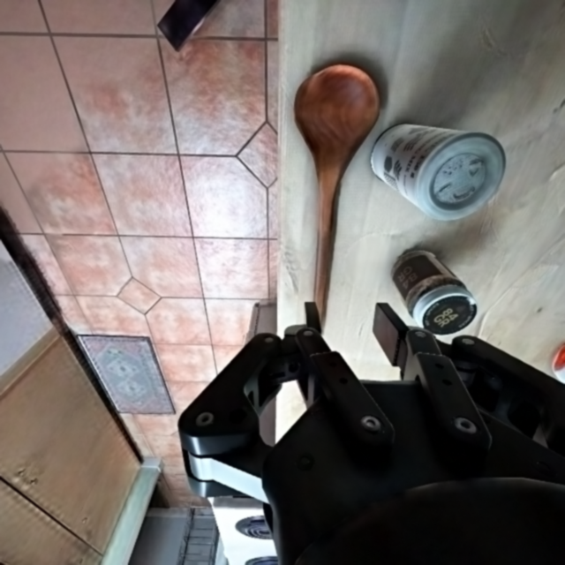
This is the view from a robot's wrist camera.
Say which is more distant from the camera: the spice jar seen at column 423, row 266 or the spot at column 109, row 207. The spot at column 109, row 207.
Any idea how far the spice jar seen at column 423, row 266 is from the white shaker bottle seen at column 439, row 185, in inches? That's roughly 5.0in.
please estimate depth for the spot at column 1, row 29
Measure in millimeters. 907mm from the camera.
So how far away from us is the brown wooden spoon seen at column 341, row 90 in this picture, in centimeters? 22.2cm, roughly.
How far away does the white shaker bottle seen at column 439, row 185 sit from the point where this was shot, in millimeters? 164mm, roughly.
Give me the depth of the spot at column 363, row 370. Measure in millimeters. The spot at column 363, row 370 sits about 418mm away.
